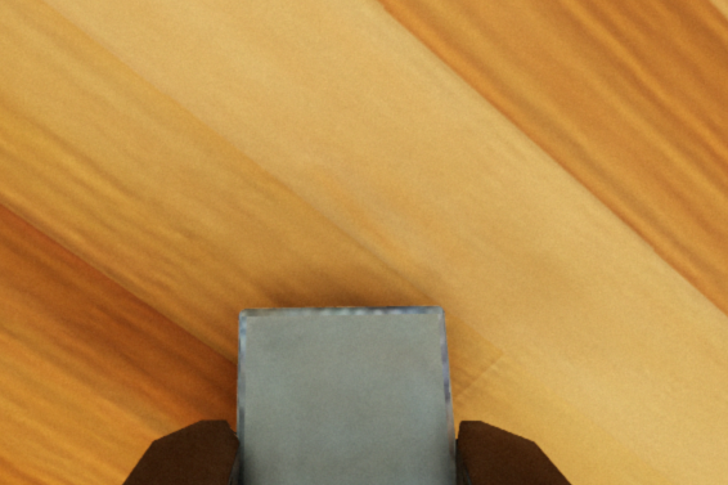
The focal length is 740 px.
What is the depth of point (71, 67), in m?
0.11
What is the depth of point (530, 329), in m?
0.12
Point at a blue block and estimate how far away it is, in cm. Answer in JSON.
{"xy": [336, 393], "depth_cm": 10.0}
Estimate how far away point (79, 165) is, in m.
0.11
